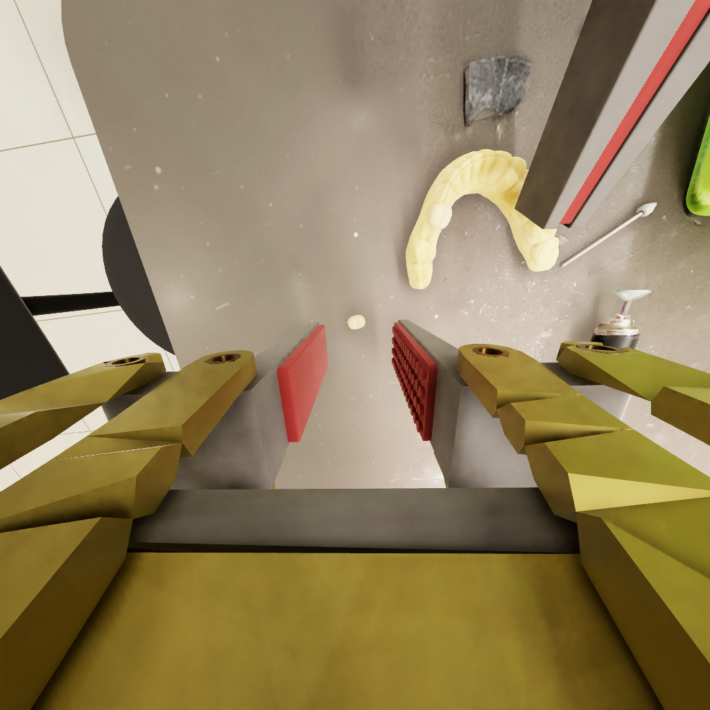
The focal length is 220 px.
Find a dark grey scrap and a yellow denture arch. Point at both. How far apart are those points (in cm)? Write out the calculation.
Dark grey scrap: at (501, 89), depth ≈ 9.2 cm
Yellow denture arch: at (457, 177), depth ≈ 9.0 cm
Difference across the image ≈ 4.3 cm
Depth difference = 9.2 - 9.0 = 0.2 cm
Distance = sqrt(difference across the image^2 + depth difference^2) = sqrt(4.3^2 + 0.2^2) = 4.3 cm
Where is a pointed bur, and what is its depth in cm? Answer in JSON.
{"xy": [642, 210], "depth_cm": 10.5}
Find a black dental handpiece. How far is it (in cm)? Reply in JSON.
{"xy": [610, 331], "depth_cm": 11.2}
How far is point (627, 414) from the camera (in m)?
0.14
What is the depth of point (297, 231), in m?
0.11
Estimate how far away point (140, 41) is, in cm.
9.1
